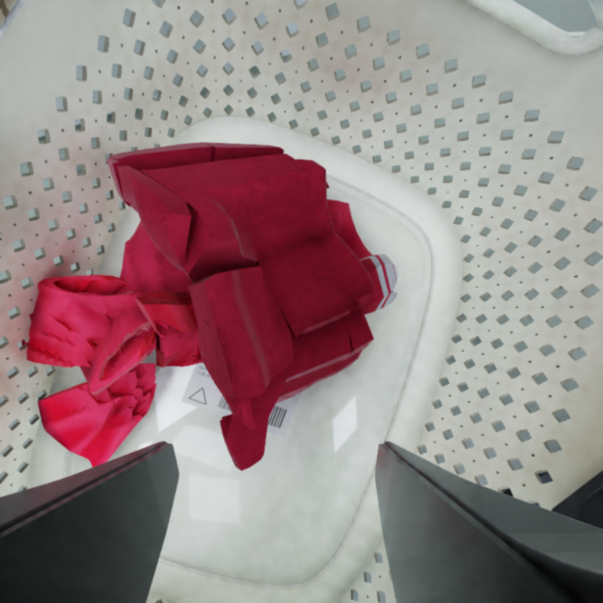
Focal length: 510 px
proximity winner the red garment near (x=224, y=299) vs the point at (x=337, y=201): the red garment near (x=224, y=299)
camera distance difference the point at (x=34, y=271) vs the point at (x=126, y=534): 12.2cm
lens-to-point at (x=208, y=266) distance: 18.7cm
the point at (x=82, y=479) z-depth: 7.3cm
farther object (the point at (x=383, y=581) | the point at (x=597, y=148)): the point at (x=383, y=581)
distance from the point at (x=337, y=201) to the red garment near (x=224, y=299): 12.3cm
